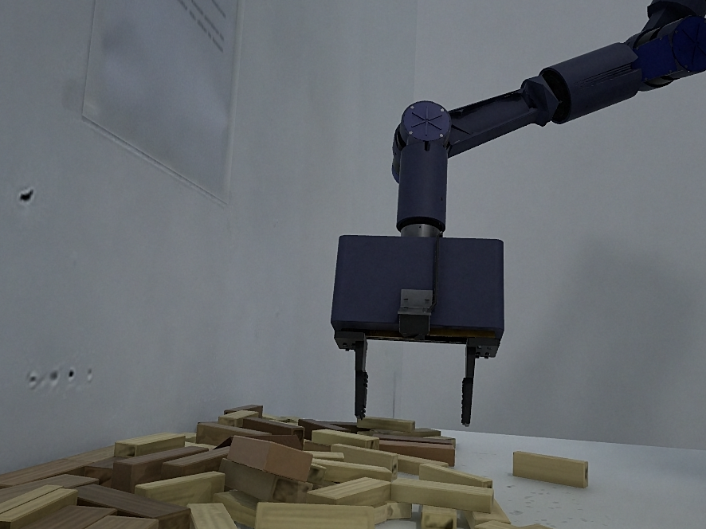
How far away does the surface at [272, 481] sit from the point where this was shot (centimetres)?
30.3 centimeters
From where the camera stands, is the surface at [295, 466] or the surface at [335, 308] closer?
the surface at [295, 466]
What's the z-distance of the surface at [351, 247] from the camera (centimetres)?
58.0 centimeters
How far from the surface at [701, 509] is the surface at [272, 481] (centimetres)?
27.2 centimeters
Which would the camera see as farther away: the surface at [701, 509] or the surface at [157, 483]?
the surface at [701, 509]
